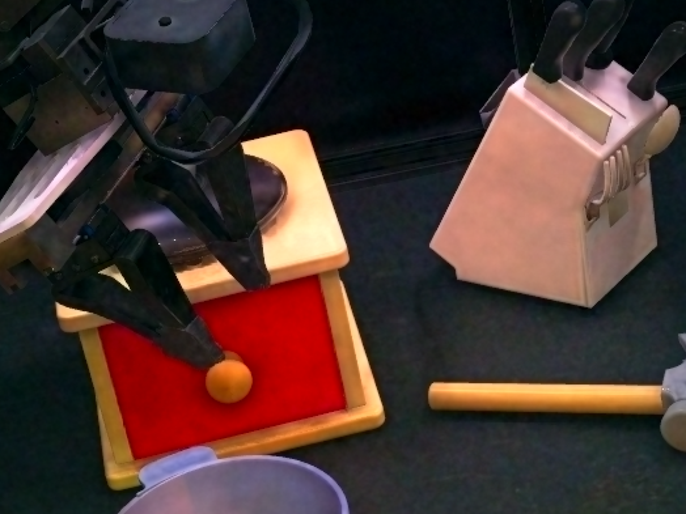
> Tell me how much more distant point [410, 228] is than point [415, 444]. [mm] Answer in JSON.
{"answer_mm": 198}
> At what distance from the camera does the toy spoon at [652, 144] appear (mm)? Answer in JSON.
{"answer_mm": 1194}
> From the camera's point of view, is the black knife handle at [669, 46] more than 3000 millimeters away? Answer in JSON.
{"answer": false}
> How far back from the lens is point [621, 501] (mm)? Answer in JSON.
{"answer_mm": 1076}
